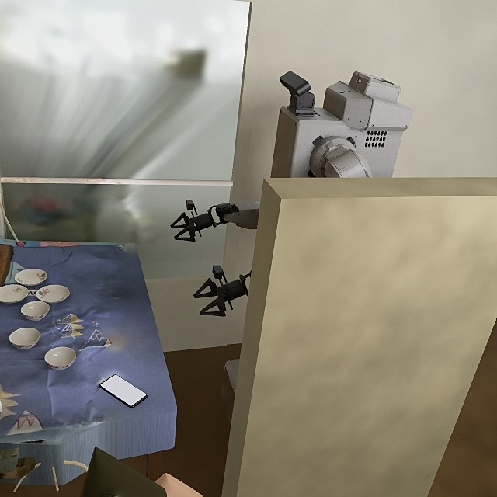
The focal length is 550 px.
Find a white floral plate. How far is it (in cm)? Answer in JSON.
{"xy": [57, 291], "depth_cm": 202.7}
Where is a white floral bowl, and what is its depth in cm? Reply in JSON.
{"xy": [24, 340], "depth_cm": 176.4}
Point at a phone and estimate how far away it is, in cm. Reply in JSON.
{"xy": [123, 394], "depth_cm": 160.1}
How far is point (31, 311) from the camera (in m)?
1.894
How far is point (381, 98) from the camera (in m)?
1.804
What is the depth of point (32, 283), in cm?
206.0
